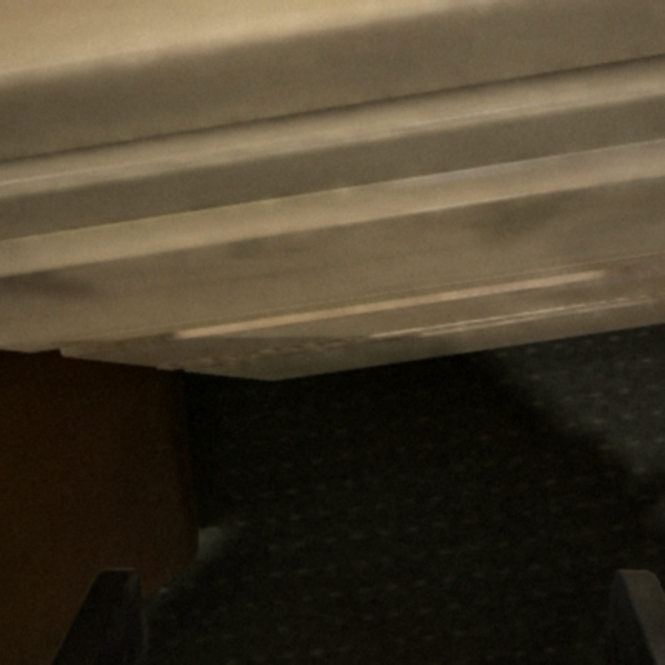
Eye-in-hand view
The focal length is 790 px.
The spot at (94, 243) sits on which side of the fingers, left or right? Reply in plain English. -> To reach the spot at (94, 243), the hand has to go left.
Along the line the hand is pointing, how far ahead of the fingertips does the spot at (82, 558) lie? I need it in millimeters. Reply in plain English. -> The gripper's remaining advance to be level with the spot at (82, 558) is 241 millimeters.
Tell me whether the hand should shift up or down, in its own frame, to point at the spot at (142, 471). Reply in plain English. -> In the tool frame, the vertical direction toward the spot at (142, 471) is down.
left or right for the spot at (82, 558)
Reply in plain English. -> Horizontally, the spot at (82, 558) is offset from the gripper to the left.
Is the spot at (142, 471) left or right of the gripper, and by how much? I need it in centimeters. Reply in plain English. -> The side offset from the fingertips to the spot at (142, 471) works out to 17.5 centimeters to the left.
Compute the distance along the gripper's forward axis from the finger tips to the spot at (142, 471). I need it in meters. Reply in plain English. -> The spot at (142, 471) lies ahead of the gripper tips, along the gripper axis, by 0.357 meters.
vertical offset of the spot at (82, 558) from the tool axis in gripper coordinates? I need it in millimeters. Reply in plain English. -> The TCP, moving up or down in the gripper frame to center on the spot at (82, 558), needs to go 193 millimeters down.
